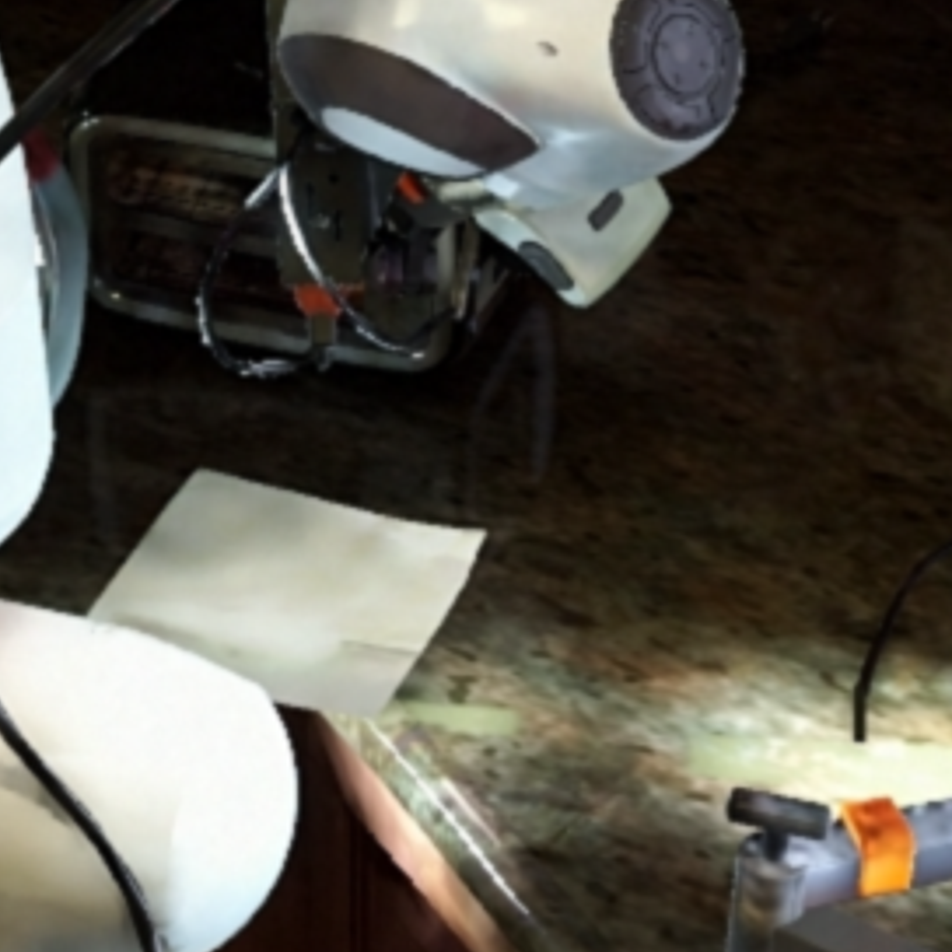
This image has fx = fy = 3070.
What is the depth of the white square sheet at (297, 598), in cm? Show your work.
Actual size ~ 16.1 cm
Edges: (126, 560), (437, 629)
Size in pixels = sqrt((437 - 126)**2 + (629 - 560)**2) = 319 px
Distance from the camera = focal length * actual size / size in pixels = 3070 * 16.1 / 319 = 154.9 cm
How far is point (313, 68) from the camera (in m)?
1.21
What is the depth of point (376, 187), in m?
1.34
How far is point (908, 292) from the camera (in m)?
1.73
